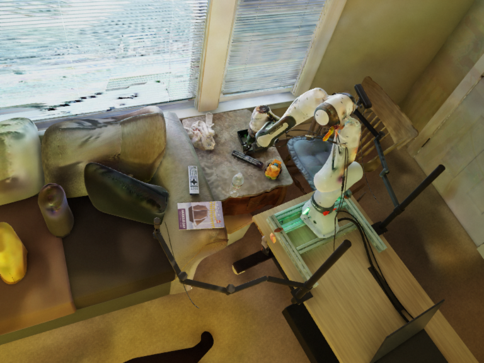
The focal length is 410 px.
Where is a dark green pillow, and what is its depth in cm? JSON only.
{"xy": [98, 184], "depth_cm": 206.3}
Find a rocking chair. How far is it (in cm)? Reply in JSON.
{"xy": [402, 137], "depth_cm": 256.1}
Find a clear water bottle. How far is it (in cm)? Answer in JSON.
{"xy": [237, 188], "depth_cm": 228.0}
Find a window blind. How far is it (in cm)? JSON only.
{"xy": [275, 34], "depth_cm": 244.8}
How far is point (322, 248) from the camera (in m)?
2.108
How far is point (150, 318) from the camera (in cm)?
245.6
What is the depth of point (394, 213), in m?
2.112
